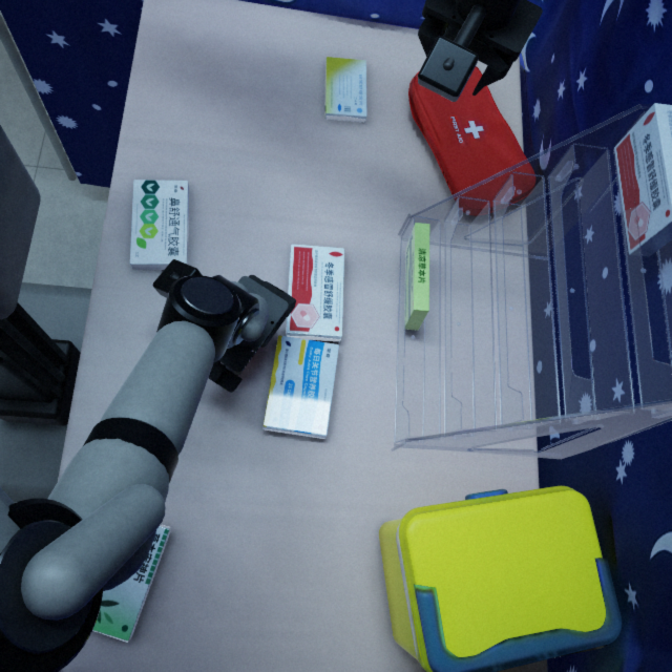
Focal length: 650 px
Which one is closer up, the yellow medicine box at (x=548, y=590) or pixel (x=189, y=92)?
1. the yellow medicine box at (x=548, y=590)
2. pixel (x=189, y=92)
1

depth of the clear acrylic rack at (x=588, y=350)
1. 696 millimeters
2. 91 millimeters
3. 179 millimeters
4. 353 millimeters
1

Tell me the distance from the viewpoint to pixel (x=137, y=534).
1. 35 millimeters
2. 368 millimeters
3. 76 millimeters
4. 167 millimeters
2

